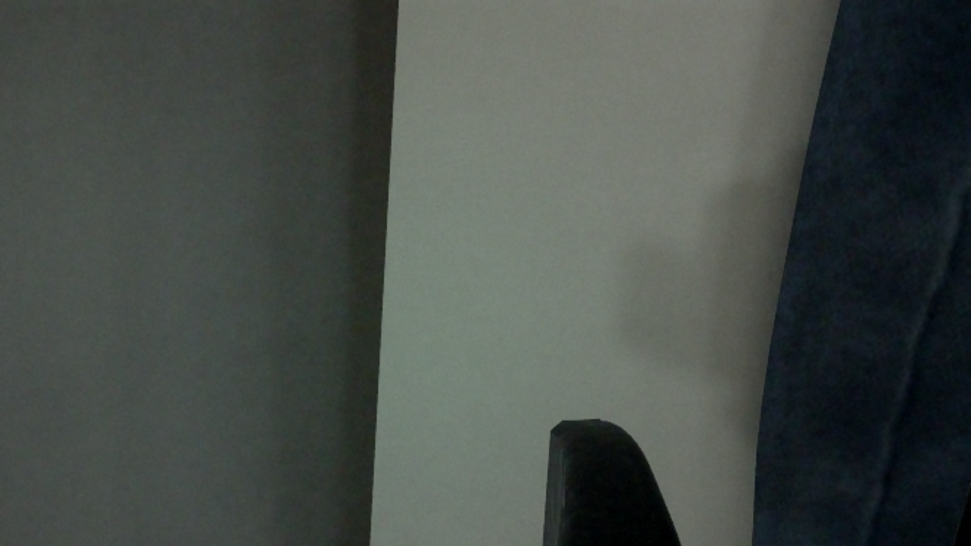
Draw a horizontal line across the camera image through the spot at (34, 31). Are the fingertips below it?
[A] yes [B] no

A

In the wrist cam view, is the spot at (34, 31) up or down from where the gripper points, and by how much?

Up by 18 mm

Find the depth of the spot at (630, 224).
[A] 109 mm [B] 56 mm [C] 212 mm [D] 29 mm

C

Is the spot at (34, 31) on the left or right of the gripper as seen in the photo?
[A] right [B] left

B

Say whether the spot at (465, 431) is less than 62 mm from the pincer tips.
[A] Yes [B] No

B

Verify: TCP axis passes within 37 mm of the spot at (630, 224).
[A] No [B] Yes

B

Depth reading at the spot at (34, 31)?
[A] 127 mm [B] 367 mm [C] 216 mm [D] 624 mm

C

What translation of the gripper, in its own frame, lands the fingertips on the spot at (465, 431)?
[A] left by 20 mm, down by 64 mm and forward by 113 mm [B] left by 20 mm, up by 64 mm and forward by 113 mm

A

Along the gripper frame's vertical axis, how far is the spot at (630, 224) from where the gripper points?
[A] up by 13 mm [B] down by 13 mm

B

